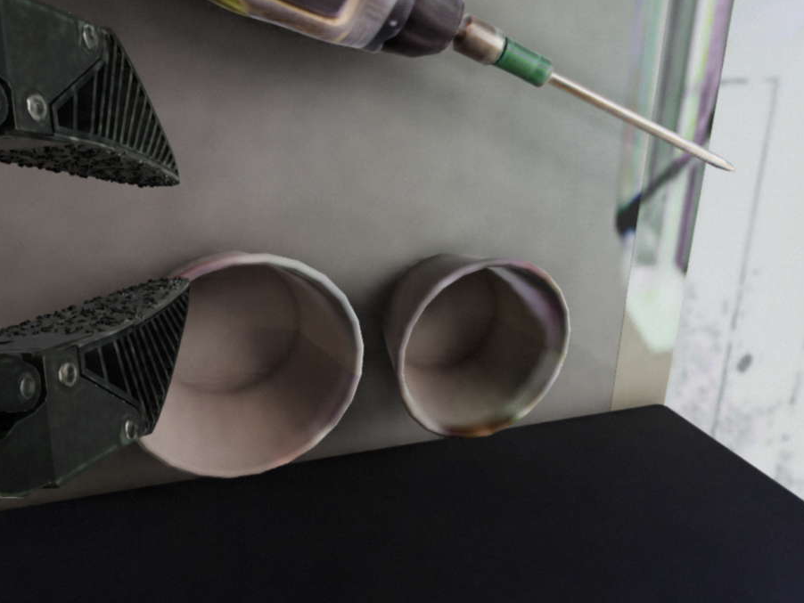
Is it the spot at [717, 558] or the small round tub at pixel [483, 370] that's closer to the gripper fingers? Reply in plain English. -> It would be the small round tub at pixel [483, 370].
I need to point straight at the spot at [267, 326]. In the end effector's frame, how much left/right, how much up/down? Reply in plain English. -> Aligning the claw with the spot at [267, 326] in gripper coordinates takes 0.004 metres to the left and 0.044 metres down.
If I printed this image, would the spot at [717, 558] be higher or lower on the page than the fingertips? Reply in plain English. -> The spot at [717, 558] is lower in the image.
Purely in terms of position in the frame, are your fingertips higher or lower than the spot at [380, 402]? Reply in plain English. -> In the frame, the fingertips appear higher than the spot at [380, 402].
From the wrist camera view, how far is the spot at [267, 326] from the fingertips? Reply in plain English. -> About 0.112 metres.
